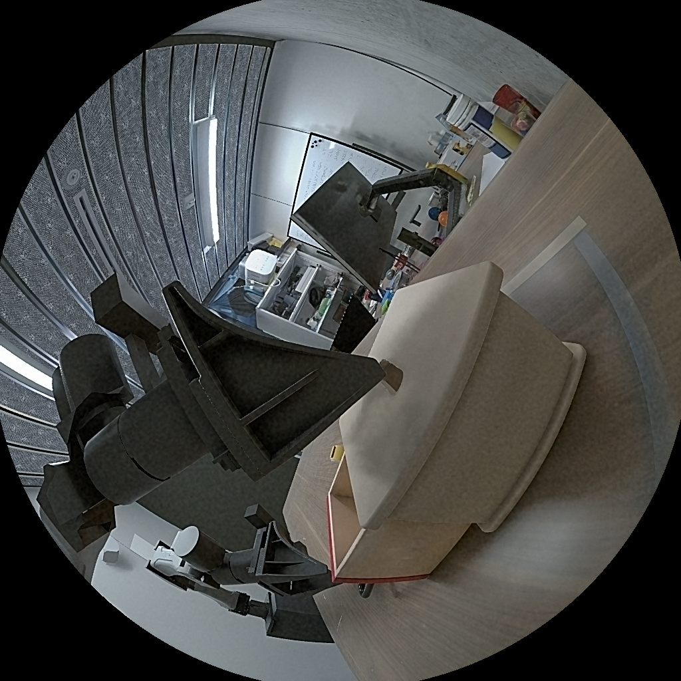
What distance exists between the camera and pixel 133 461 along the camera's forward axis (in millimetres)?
93

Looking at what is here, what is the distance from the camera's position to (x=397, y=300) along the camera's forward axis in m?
0.218

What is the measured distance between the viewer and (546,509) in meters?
0.085

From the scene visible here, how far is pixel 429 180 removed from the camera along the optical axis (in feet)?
1.798

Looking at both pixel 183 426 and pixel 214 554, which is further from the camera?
pixel 214 554

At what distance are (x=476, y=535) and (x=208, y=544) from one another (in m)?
0.322

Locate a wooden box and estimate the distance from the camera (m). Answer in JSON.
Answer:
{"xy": [427, 421], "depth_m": 0.096}

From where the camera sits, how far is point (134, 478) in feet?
0.301

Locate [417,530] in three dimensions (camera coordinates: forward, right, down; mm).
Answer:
(123, 53, 130)

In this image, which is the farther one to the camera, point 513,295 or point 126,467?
point 513,295

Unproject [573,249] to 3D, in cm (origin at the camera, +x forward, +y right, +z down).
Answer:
(12.9, 20.5, -8.0)

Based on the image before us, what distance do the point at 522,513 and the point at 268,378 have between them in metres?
0.189

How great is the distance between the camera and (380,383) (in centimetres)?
17.4

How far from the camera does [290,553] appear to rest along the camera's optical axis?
0.214 metres

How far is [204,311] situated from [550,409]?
208 mm

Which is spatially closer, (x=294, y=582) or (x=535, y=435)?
(x=535, y=435)

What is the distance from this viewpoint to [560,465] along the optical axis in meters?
0.093

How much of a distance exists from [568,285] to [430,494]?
0.193m
